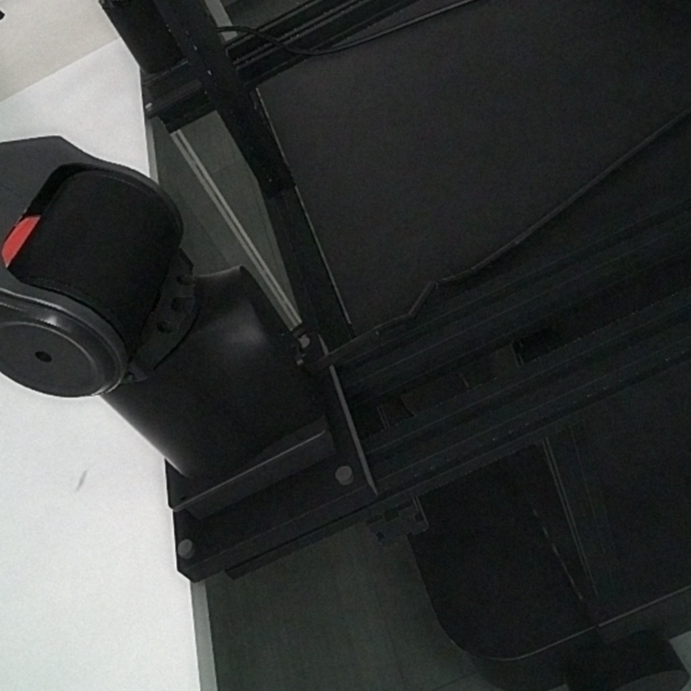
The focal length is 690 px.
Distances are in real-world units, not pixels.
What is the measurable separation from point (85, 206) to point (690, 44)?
1.643ft

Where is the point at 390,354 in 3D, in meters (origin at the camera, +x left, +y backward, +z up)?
(-0.028, -0.430, -0.006)

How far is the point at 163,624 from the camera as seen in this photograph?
0.365m

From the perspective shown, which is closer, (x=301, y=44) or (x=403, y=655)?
(x=301, y=44)

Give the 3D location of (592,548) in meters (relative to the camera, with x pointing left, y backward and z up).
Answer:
(-0.239, -0.679, -0.197)

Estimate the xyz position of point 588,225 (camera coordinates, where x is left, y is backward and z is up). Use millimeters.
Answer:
(-165, -470, 81)

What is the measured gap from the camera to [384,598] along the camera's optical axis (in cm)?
112.8

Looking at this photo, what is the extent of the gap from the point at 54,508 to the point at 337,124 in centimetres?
43.8

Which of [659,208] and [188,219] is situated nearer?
[659,208]

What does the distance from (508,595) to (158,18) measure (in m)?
0.792

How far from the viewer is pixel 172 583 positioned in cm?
37.9

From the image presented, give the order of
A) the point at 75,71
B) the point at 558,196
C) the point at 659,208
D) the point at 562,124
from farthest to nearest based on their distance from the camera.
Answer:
1. the point at 75,71
2. the point at 562,124
3. the point at 558,196
4. the point at 659,208

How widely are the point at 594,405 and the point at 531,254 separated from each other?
134 mm

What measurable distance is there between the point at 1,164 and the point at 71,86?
31.50 inches

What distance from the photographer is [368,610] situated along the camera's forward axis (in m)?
1.125

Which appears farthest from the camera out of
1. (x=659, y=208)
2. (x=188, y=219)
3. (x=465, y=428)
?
(x=188, y=219)

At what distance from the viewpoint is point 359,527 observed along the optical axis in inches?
48.30

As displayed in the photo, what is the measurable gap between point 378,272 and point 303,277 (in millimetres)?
76

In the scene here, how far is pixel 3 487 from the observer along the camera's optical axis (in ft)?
1.582

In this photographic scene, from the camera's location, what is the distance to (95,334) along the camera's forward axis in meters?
0.268

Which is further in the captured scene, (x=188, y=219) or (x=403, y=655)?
(x=188, y=219)

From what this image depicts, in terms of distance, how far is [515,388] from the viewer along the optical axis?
1.258 ft

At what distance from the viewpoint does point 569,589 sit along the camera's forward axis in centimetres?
84.0
